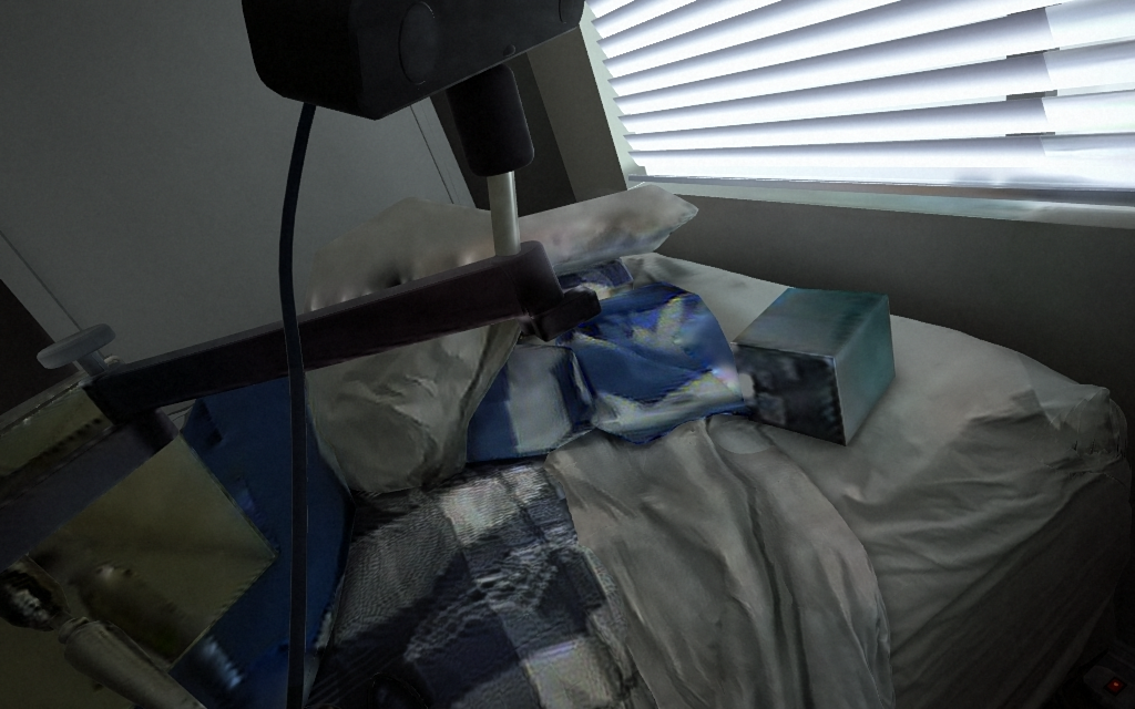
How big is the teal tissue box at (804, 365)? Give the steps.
True span ≈ 18.0 cm
Edges: (734, 362), (895, 371)
Span in pixels = √((895 − 734)² + (371 − 362)²) = 161 px
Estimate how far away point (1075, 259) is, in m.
0.669
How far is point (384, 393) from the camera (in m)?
0.728
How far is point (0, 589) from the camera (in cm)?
45.4
